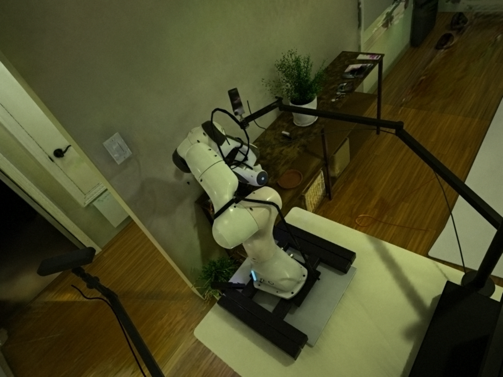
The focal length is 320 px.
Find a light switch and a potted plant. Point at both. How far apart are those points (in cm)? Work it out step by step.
Light switch: at (114, 143), depth ≈ 137.3 cm
Potted plant: at (310, 102), depth ≈ 196.1 cm
Difference across the image ≈ 100.5 cm
Depth difference = 196.1 − 137.3 = 58.8 cm
Distance = √(difference across the image² + depth difference²) = √(100.5² + 58.8²) = 116.4 cm
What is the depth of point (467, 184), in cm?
234.8
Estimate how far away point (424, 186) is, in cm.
244.4
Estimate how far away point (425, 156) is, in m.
1.048
